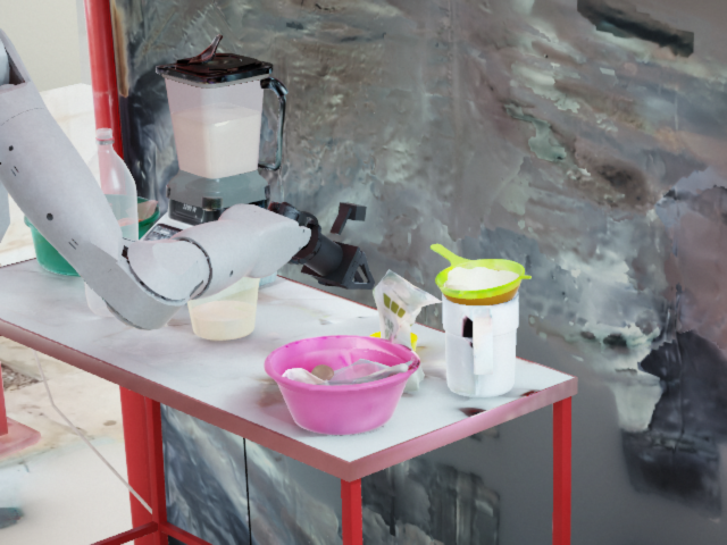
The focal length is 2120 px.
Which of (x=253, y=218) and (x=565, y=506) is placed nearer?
(x=253, y=218)

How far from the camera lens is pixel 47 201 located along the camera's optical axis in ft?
9.663

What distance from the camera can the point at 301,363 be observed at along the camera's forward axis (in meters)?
3.394

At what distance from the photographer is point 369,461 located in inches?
126.01

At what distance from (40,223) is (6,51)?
0.270 m

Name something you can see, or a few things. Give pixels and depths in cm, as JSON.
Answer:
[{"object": "white pitcher", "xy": [487, 368], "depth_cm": 335.0}, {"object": "pink plastic basin", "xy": [377, 400], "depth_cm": 324.6}, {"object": "green strainer", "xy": [475, 287], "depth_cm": 345.3}, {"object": "black lidded blender jar", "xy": [226, 145], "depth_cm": 385.9}]

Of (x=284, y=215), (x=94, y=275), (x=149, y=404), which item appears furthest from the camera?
(x=149, y=404)

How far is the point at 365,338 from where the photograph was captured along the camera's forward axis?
3.413 m

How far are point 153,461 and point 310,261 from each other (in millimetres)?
1197

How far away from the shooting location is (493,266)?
3.457m

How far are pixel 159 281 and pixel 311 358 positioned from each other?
0.525 metres

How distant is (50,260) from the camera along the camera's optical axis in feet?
13.314

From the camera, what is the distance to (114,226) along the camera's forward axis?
295.6 cm

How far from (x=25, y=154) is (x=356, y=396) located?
0.637 meters

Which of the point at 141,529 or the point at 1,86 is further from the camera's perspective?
the point at 141,529

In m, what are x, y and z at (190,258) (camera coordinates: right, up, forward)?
(-0.245, 0.020, 3.005)

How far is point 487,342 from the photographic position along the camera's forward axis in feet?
10.940

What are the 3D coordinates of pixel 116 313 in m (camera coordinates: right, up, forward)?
(-0.344, -0.058, 2.958)
